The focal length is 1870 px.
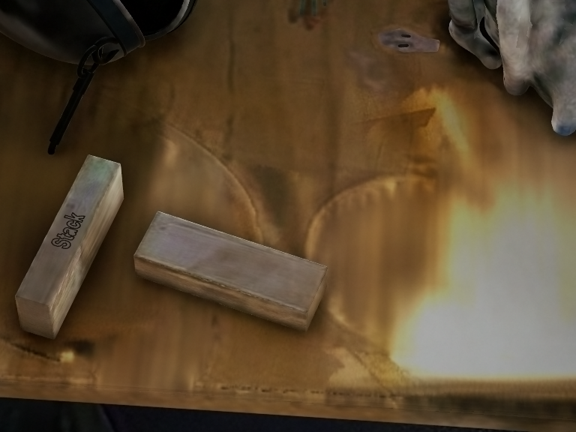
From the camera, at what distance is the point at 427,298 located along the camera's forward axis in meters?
0.764

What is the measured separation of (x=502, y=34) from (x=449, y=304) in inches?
4.75

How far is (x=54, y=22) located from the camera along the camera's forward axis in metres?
0.795

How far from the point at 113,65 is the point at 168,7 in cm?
4.0

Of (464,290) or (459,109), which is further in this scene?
(459,109)

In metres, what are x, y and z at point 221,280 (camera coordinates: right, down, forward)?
(-0.027, 0.026, 0.749)

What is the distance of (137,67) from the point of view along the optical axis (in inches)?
32.85

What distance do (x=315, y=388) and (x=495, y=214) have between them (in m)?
0.115

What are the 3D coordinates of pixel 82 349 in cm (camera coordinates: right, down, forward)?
(-8.2, 5.3, 74.7)

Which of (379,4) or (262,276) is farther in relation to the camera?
(379,4)

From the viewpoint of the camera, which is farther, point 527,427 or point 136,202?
point 136,202

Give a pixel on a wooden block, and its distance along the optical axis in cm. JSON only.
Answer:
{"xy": [271, 273], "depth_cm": 75.2}

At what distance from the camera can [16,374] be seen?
73.9 centimetres

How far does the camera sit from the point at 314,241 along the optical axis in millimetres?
780

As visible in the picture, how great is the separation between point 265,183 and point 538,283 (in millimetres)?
123

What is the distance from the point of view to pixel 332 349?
2.455 feet

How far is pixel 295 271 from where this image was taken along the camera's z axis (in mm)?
753

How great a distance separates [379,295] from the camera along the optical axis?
764 mm
